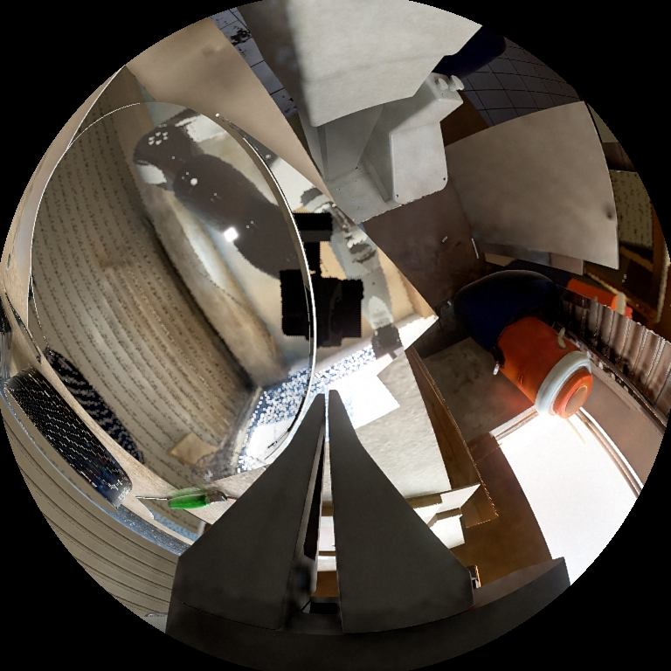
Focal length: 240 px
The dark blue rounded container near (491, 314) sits 818 mm from the camera.
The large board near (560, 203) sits 423 mm from the camera.
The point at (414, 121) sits 378 mm from the camera.
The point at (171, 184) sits 80 mm from the camera.
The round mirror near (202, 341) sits 119 mm from the camera.
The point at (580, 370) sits 437 mm from the camera.
